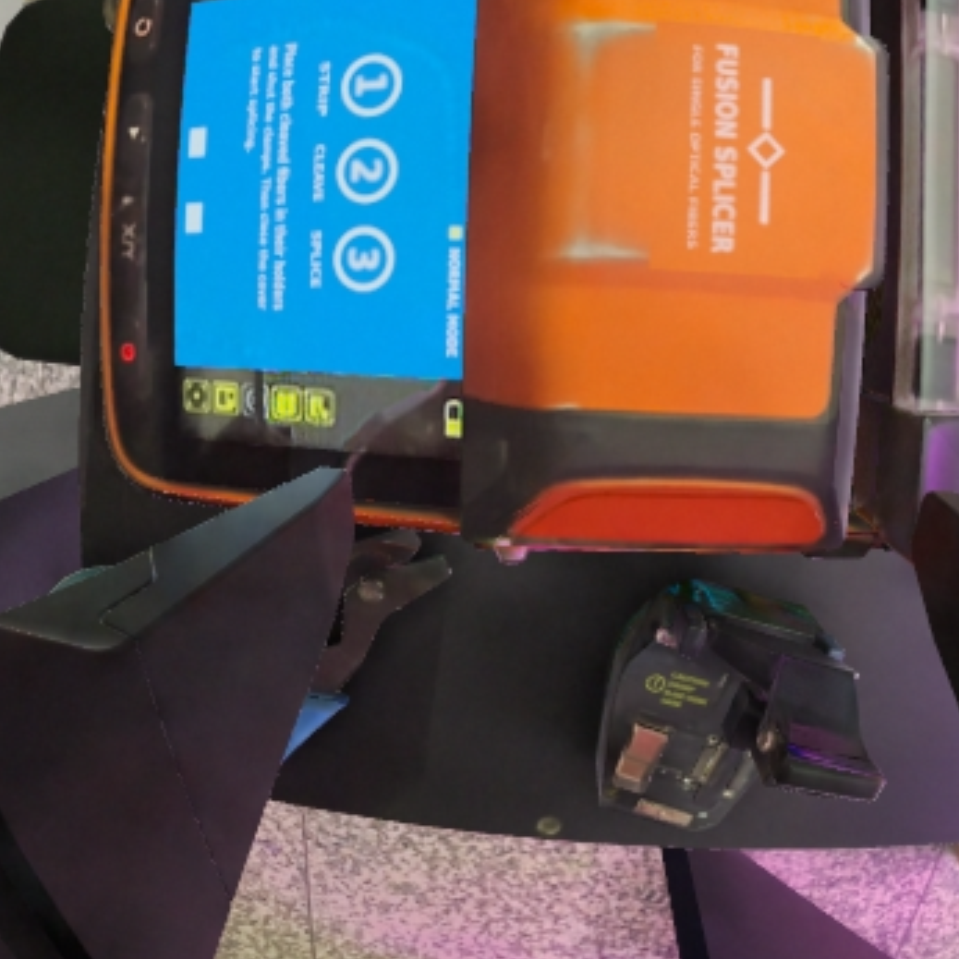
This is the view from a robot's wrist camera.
In this image, how far are the gripper's fingertips from the orange fusion splicer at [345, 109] (cm)? No need to be exact.
Answer: approximately 10 cm
Give me the fingertip distance to the black fiber cleaver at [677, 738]. (Unit: cm) No need to be exact.
Answer: approximately 15 cm
In the image from the wrist camera, what shift lines the gripper up on point [938, 56] (cm)? No need to be exact.
Answer: right by 5 cm, up by 6 cm
My fingers vs point [943, 151]: how far apart, left to right (cm)? No need to be exact.
Answer: right by 5 cm
To aim straight at point [943, 151], how far up or down in the gripper frame should the gripper travel (cm)? No need to be exact.
Answer: up by 5 cm
How far forward until the jaws are level with point [943, 151] (cm)? No need to be exact.
Answer: approximately 3 cm
